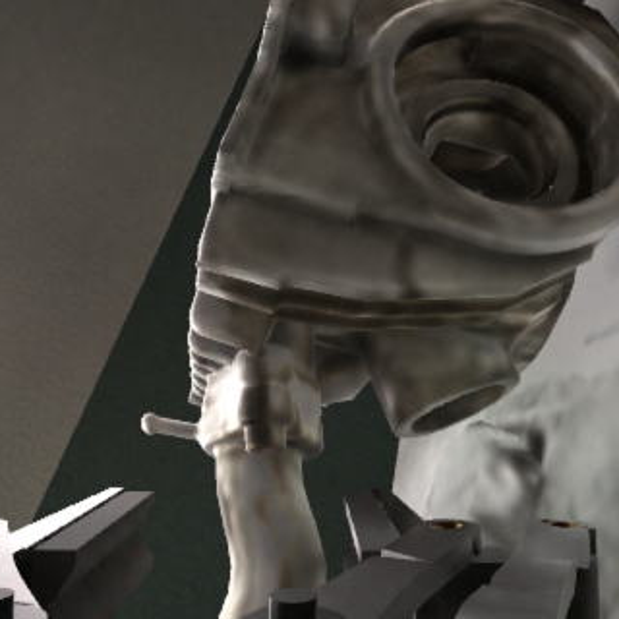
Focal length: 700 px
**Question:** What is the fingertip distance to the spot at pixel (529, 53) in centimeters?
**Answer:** Something like 15.5cm.

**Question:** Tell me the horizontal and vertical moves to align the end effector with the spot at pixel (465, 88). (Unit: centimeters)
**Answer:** Adjust 6.0cm right and 12.2cm up.

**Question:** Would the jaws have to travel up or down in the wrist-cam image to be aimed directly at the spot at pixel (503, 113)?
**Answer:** Up, as the camera sees it.

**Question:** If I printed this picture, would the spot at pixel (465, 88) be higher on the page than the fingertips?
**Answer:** Yes.

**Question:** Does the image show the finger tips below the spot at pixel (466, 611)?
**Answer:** No.

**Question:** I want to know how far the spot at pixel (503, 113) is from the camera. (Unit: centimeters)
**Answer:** I'd estimate 20.3cm.

